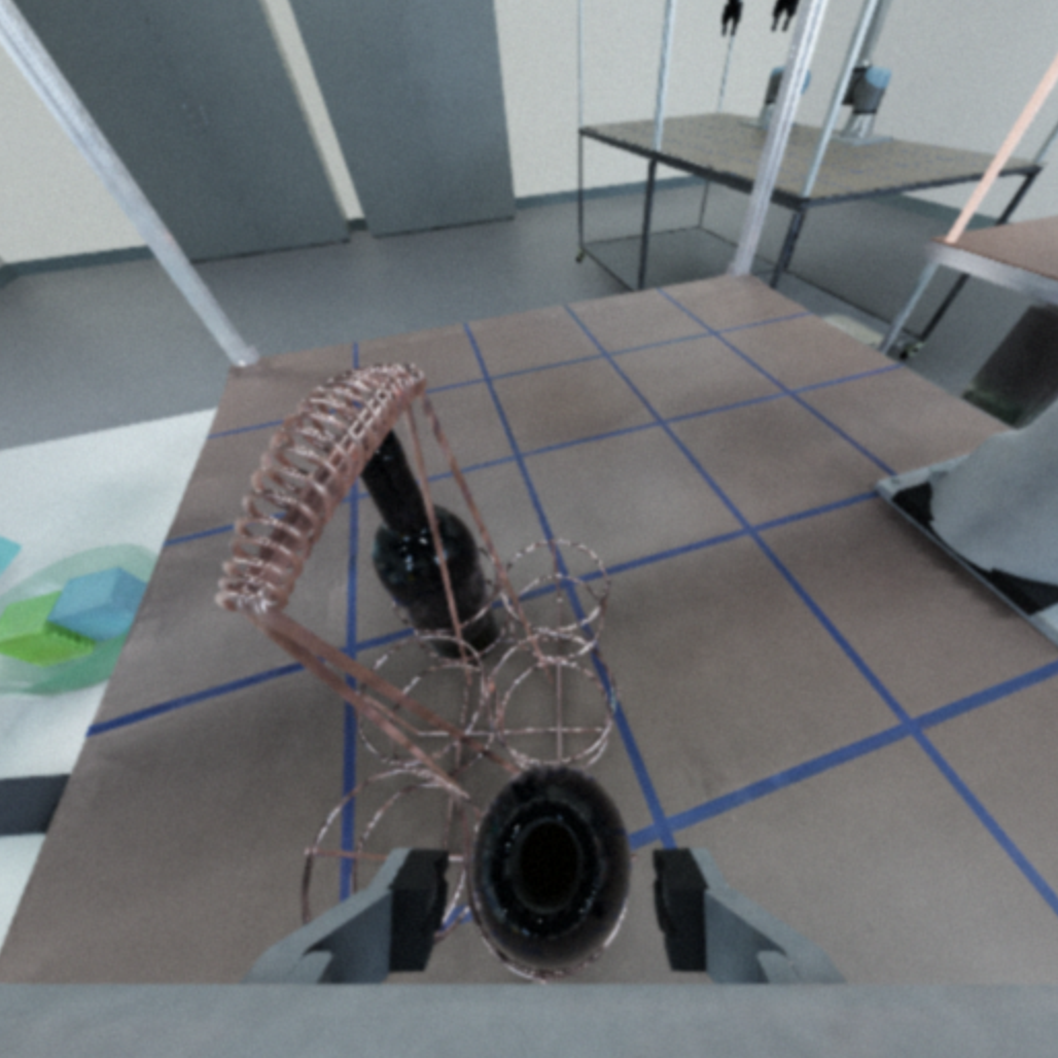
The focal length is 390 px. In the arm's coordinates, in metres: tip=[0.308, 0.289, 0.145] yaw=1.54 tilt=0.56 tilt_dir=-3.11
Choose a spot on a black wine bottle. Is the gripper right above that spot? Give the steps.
Black wine bottle: at (552, 877)
Spot straight below the gripper: (570, 853)
Gap right in the image ≈ -0.013 m
Gap up in the image ≈ -0.013 m
Image right, in the arm's axes = (cos(yaw), sin(yaw)) = (cos(1.54), sin(1.54)) = (0.031, 1.000)
Image up, in the arm's axes = (-sin(yaw), cos(yaw)) = (-1.000, 0.031)
Move = gap right × image right + gap up × image up = -0.013 × (0.031, 1.000) + (-0.013) × (-1.000, 0.031) = (0.013, -0.013) m
New position = tip + move = (0.308, 0.289) + (0.013, -0.013) = (0.321, 0.276) m
Length of the move = √(0.013² + (-0.013)²) = 0.018 m
Lined up (within 0.02 m)? 0.018 < 0.02, so yes
